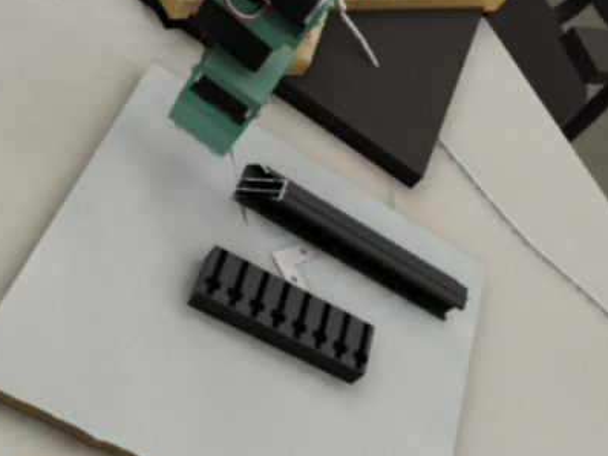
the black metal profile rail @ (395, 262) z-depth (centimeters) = 59
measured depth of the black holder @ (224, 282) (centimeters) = 53
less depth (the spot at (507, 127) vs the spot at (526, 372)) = spot at (526, 372)
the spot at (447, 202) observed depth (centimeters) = 72
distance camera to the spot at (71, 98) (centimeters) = 59
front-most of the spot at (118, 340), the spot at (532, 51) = spot at (118, 340)
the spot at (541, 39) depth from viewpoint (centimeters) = 148
